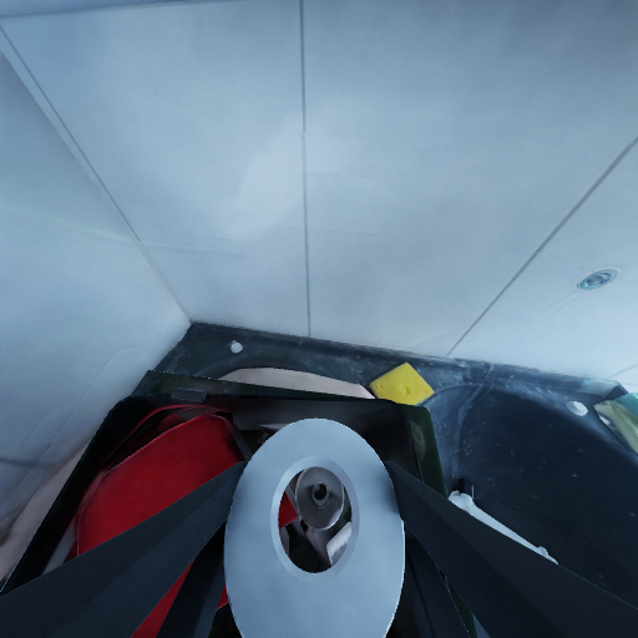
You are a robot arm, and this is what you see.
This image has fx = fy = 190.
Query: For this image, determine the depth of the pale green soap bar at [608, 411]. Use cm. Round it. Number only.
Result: 36
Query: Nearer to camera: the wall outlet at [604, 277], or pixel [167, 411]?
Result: pixel [167, 411]
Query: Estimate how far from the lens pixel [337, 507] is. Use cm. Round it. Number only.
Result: 10
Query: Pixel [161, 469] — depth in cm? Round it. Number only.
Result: 9
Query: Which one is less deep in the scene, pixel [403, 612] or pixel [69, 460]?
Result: pixel [403, 612]
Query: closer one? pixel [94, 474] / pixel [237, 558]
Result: pixel [237, 558]
